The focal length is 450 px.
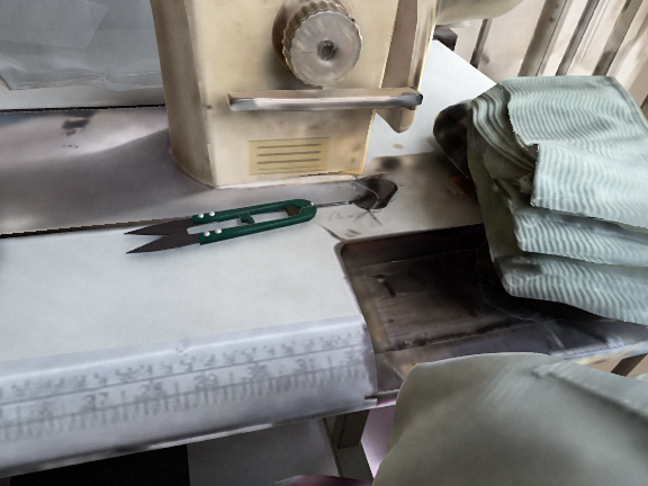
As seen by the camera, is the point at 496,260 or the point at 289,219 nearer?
the point at 496,260

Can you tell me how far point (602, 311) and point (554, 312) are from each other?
0.146ft

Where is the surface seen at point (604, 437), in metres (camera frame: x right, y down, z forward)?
(0.061, 0.042, 0.103)

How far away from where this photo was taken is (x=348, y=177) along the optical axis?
36.1 centimetres

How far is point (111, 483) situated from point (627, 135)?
88.7 centimetres

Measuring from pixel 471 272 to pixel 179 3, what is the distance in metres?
0.255

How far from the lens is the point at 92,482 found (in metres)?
0.772

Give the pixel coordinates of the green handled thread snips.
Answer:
(305, 210)

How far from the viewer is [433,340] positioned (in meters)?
0.280

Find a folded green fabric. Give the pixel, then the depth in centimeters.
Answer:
[577,165], 25.5 centimeters

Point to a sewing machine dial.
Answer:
(332, 48)

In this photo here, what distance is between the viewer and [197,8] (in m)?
0.259

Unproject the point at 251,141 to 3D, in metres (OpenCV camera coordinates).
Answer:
(-0.052, -0.072, 0.319)

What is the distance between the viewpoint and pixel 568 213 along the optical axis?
240 mm

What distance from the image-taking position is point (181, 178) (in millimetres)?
342

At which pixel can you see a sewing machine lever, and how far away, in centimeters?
(305, 101), 28.0 centimeters

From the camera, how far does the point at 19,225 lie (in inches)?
11.28

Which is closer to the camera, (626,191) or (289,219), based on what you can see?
(626,191)

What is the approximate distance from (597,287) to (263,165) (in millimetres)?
222

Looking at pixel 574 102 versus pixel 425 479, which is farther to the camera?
pixel 574 102

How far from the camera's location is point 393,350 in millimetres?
272
